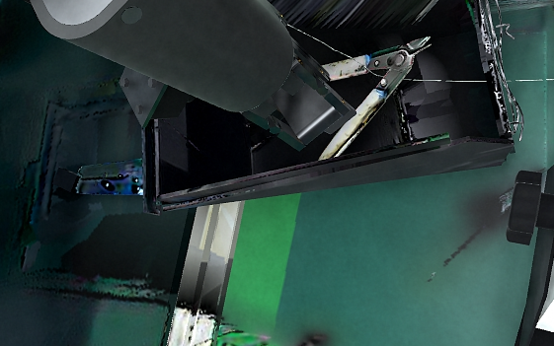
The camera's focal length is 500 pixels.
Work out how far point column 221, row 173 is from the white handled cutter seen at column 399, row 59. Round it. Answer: 15 centimetres
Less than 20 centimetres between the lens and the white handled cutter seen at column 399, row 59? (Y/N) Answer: N
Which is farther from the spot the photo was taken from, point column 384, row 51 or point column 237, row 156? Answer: point column 237, row 156
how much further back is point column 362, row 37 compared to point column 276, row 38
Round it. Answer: 18 centimetres
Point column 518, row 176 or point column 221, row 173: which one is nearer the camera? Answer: point column 518, row 176
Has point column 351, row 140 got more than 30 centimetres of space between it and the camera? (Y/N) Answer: Y
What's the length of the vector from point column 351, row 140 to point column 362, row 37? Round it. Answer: 7 centimetres
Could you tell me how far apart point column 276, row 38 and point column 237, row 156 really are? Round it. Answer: 22 centimetres
